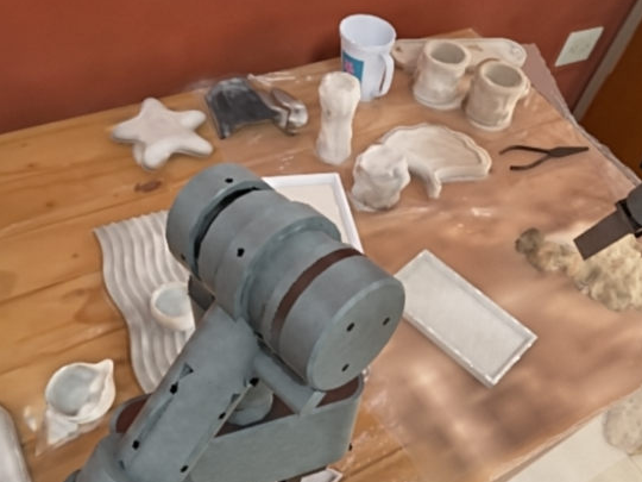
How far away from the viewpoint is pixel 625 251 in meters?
0.80

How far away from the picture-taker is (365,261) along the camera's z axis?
19.6 centimetres

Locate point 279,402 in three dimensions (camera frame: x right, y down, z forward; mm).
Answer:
(-25, 104, 324)

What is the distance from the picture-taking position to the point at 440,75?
947 millimetres

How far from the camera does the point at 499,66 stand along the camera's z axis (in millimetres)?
964

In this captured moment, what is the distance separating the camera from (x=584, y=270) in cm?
75.3

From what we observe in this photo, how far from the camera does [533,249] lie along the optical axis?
77.9cm

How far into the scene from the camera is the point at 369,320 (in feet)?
0.63

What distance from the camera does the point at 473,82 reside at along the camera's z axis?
949mm

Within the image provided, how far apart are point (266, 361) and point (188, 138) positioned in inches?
26.51

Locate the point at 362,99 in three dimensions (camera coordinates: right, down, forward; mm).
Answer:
(71, -211, 966)

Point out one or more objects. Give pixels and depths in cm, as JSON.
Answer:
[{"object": "white rectangular tray", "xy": [465, 331], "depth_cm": 67.7}, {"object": "beige jar", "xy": [498, 98], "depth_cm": 92.8}]
